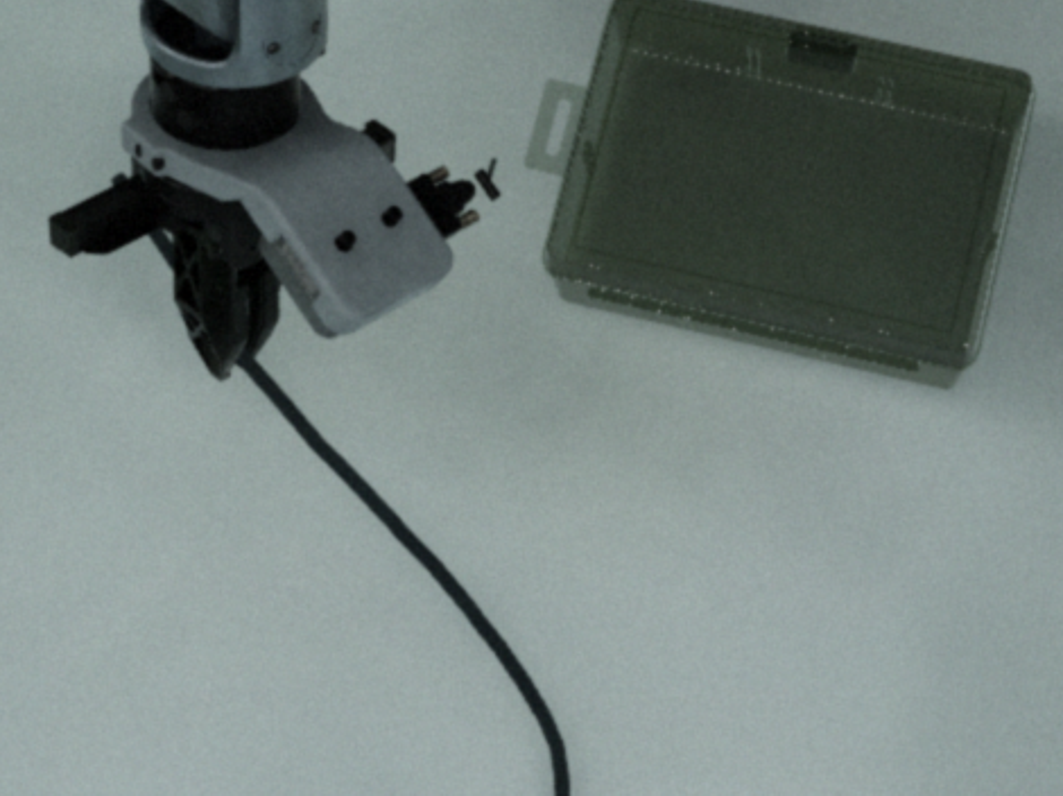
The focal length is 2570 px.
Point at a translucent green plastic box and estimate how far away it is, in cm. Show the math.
Location: (835, 182)
Opposite edges: (534, 130), (1006, 234)
Size in pixels = √((1006 - 534)² + (234 - 130)²) = 483 px
Actual size ≈ 18.0 cm
Distance from the camera = focal length · actual size / size in pixels = 2570 · 18.0 / 483 = 95.8 cm
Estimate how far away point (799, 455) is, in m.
0.974
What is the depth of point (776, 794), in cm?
94.0
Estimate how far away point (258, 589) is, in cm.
96.9
